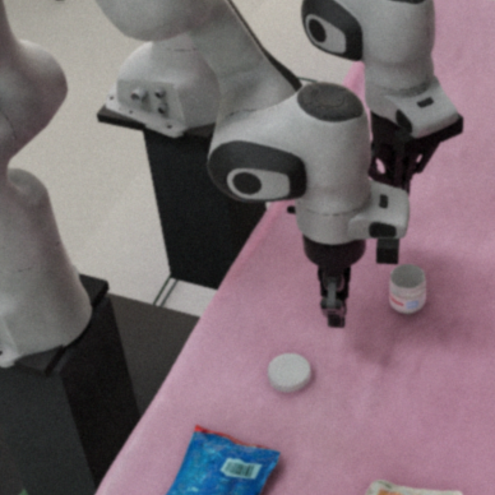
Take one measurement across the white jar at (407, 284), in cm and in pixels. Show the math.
True size ≈ 6.6 cm
Endpoints: (407, 264), (407, 313)
Size in the image = 313 − 264 = 49 px
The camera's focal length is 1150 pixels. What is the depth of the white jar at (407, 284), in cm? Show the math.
Distance = focal length × true size / size in the image = 1150 × 6.6 / 49 = 154.9 cm
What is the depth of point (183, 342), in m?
2.260
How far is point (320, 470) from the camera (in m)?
1.354
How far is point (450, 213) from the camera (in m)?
1.659
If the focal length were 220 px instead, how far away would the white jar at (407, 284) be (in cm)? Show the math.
Distance = focal length × true size / size in the image = 220 × 6.6 / 49 = 29.6 cm
